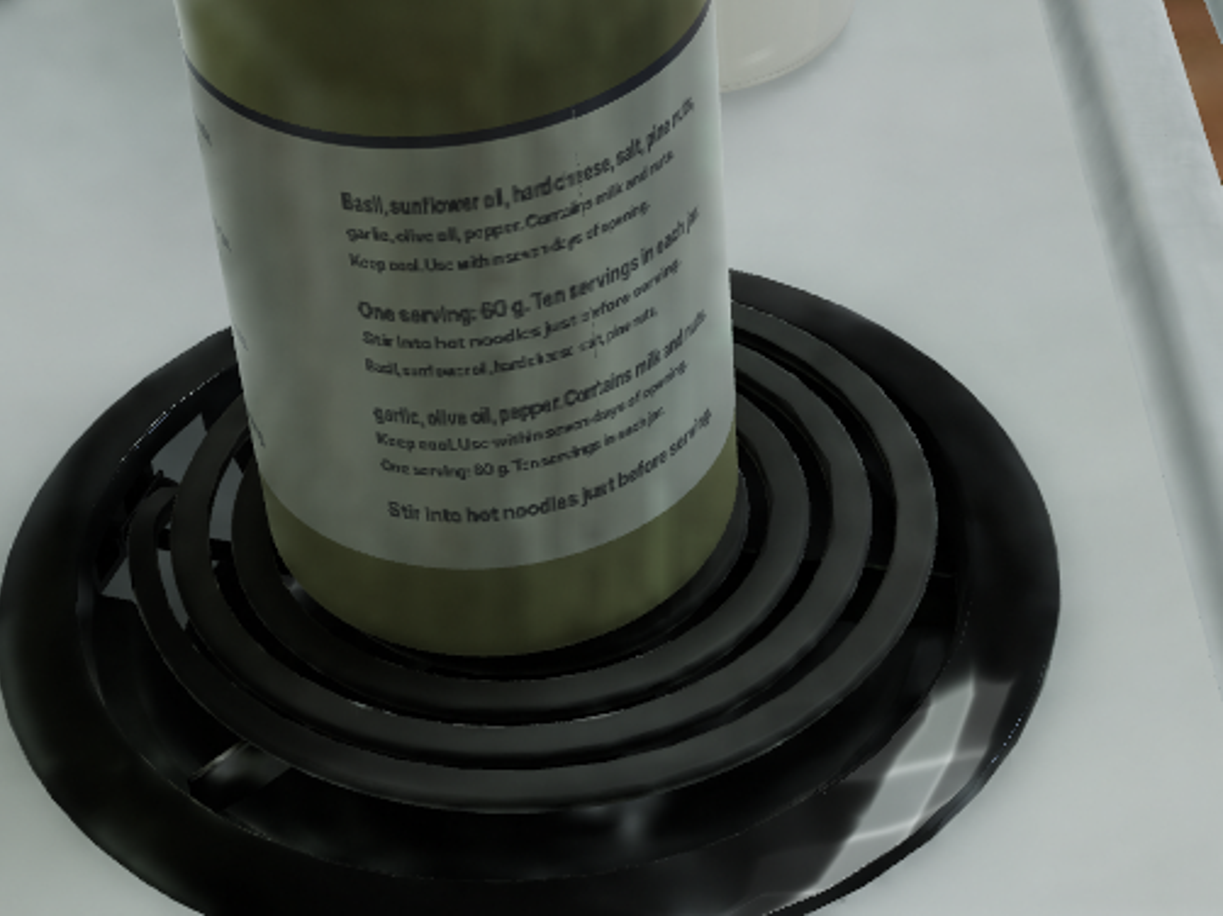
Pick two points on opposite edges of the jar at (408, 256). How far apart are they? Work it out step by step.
Physical span ≈ 8.2 cm
Opposite edges: (221, 267), (725, 240)
Span in pixels = √((725 − 221)² + (267 − 240)²) = 505 px
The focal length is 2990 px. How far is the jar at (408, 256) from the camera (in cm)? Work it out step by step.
Depth = focal length × physical span / span in pixels = 2990 × 8.2 / 505 = 48.6 cm
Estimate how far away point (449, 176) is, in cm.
44.7
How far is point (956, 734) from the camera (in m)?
0.499
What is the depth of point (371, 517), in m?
0.497
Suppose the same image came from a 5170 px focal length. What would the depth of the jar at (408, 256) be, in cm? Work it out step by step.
Depth = focal length × physical span / span in pixels = 5170 × 8.2 / 505 = 83.9 cm
